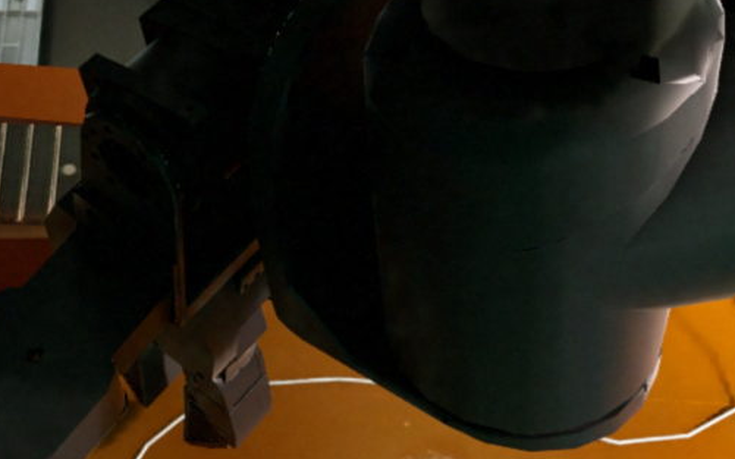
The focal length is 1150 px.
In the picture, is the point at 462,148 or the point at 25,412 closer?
the point at 462,148

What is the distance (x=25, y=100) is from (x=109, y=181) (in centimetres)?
36.8

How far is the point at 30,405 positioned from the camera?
1.046 feet

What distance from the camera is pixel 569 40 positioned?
0.792 feet

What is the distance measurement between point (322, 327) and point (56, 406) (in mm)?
79

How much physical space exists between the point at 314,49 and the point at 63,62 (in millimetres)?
792

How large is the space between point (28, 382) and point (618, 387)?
0.162 meters

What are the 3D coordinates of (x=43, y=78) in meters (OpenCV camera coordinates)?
(-0.191, -0.090, 0.663)

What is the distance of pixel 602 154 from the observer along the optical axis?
0.234m

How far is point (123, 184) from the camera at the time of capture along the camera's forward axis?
0.310 metres

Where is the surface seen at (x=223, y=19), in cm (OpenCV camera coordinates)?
(-3.8, -5.6, 30.6)

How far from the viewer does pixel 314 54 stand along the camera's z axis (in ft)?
0.935

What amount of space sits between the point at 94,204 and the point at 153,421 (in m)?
0.264

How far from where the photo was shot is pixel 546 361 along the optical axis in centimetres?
28.6

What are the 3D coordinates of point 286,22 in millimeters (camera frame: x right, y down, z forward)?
(-20, -51, 285)

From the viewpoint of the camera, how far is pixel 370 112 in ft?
0.851

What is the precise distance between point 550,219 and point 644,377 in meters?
0.090

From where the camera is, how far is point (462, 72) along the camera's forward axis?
245mm

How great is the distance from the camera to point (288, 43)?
0.927 ft
